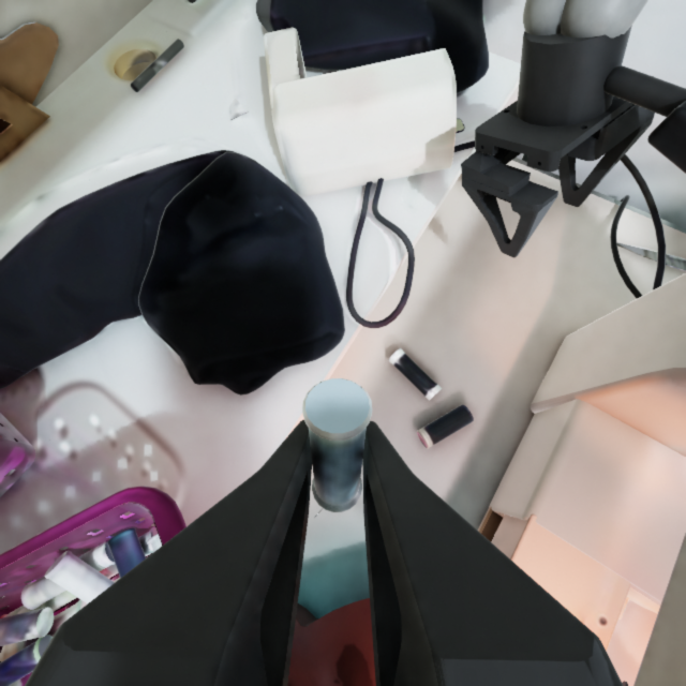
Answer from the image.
<question>what depth is the black thread spool @ (398, 360) at
I need it in centimeters. Just the number.</question>
<answer>39.2</answer>
<question>what depth is the cream box @ (378, 118) at
I need it in centimeters. Just the number.</question>
<answer>33.6</answer>
<question>what depth is the light grey spool @ (71, 567) at
I need it in centimeters. Just the number.</question>
<answer>23.3</answer>
<question>what depth is the black cord @ (377, 191) at
I need it in centimeters. Just the number.</question>
<answer>37.1</answer>
<question>what depth is the black garment @ (221, 257) at
I need it in centimeters. Just the number.</question>
<answer>30.8</answer>
<question>what depth is the surface at (562, 80) at
I need it in centimeters. Just the number.</question>
<answer>22.8</answer>
